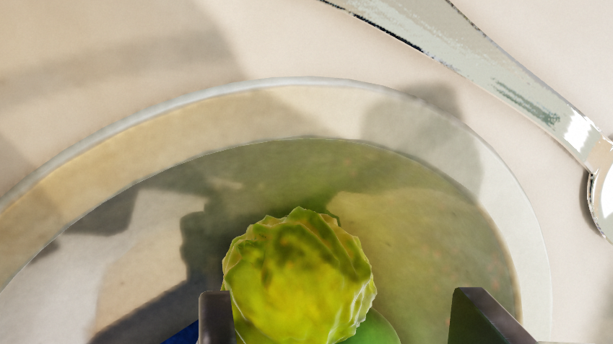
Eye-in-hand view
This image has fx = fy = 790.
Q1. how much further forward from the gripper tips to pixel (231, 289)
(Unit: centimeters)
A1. 2.9cm or so.

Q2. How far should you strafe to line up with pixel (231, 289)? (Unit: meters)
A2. 0.022m to the left to line up with pixel (231, 289).

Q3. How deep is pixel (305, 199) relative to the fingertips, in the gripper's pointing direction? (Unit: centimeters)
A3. Pixel (305, 199) is 5.1cm ahead.

